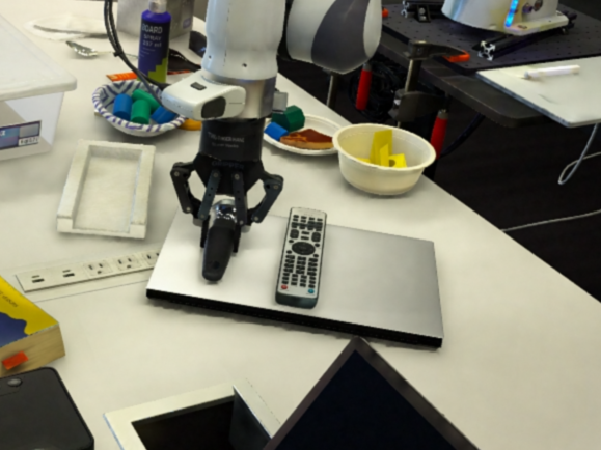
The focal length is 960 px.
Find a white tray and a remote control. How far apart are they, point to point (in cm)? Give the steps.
White tray: pixel (119, 187), depth ≈ 133.0 cm
Remote control: pixel (293, 291), depth ≈ 109.7 cm
Difference in the image plane ≈ 26.0 cm
Depth difference = 133.0 - 109.7 = 23.3 cm
Straight-line distance = sqrt(difference in the image plane^2 + depth difference^2) = sqrt(26.0^2 + 23.3^2) = 34.9 cm
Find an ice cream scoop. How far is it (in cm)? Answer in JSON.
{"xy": [226, 224], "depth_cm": 119.2}
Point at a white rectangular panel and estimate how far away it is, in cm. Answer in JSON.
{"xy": [564, 93], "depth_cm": 144.1}
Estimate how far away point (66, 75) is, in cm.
137.6
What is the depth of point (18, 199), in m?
1.289
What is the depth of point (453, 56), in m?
1.495
